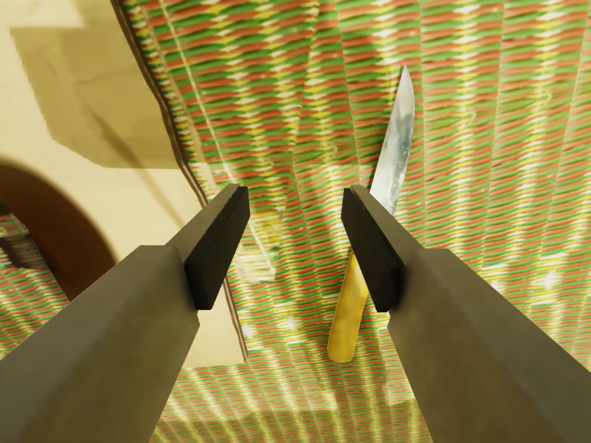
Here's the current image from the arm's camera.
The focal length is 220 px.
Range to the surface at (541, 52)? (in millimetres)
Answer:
109 mm
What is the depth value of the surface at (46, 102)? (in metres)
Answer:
0.112 m
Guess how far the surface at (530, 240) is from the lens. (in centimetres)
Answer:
14.6 cm
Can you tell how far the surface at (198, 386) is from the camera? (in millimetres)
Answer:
206 mm
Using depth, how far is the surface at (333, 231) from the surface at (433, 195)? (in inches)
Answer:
2.6 in
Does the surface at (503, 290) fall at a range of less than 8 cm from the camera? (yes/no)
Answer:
no
